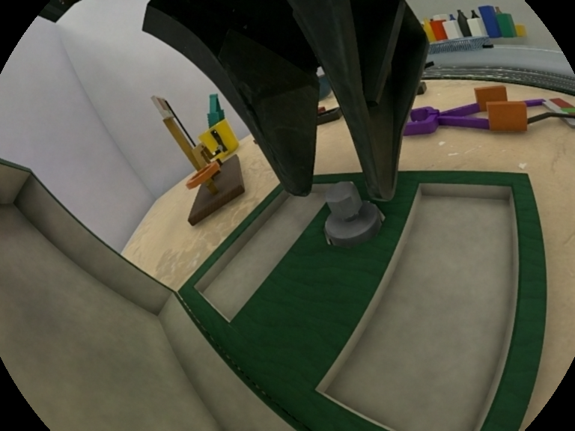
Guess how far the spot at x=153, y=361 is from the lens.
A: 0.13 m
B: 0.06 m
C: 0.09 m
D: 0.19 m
B
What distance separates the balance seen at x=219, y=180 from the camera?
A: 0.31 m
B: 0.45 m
A
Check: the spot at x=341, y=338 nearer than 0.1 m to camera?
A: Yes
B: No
A
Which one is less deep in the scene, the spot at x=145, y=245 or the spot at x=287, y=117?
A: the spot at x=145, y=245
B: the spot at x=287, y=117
B
